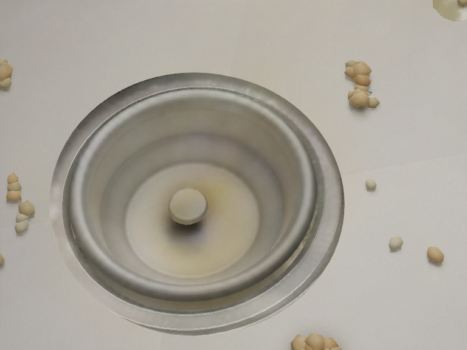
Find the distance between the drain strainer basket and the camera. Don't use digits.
Sixty-one centimetres.
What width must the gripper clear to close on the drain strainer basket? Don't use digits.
Eight centimetres.
